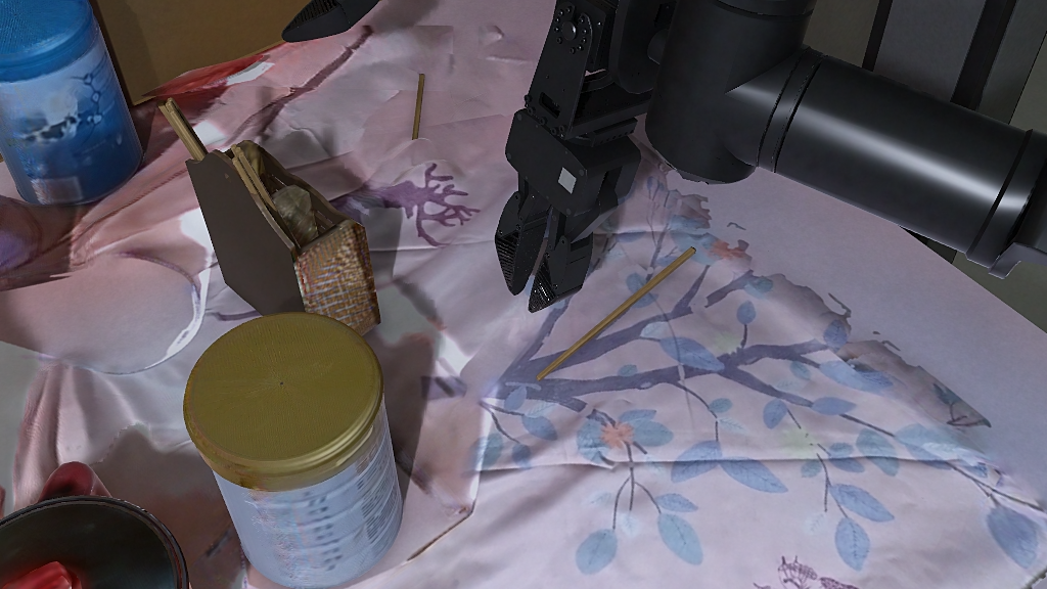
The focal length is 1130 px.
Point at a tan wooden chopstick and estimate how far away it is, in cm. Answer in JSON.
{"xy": [604, 322], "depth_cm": 99.1}
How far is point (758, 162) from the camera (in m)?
0.668
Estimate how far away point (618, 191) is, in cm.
80.0
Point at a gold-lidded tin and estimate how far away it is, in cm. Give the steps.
Location: (339, 513)
Edges: (240, 540), (398, 481)
Apparent size = √((398 − 240)² + (540 − 481)²) = 169 px
Physical size ≈ 12.1 cm
Depth = focal length × physical size / apparent size = 1130 × 12.1 / 169 = 80.9 cm
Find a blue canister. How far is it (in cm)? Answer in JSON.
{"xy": [71, 141], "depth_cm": 103.5}
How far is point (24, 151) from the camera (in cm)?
103.6
